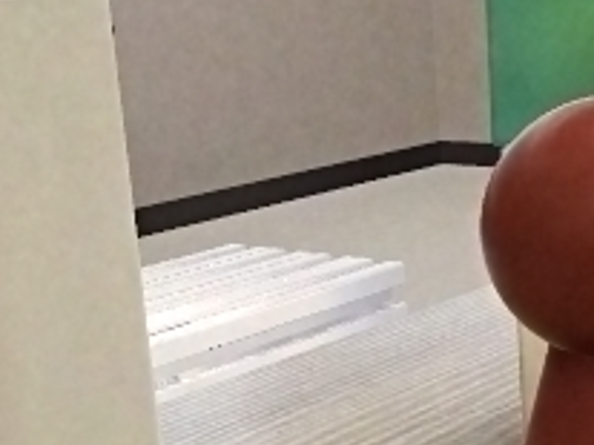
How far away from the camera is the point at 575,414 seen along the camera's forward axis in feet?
0.506

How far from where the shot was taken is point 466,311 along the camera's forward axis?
343 mm

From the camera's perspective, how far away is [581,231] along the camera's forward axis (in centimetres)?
14.3

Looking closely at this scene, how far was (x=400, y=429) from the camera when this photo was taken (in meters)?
0.258

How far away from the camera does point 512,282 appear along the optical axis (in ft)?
0.496

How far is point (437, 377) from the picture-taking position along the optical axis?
28.9 centimetres

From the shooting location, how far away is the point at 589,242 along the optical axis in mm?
143

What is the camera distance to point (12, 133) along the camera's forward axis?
4.64 inches

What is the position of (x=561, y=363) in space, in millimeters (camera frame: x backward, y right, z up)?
(-157, 32, -17)

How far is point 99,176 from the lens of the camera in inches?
4.91
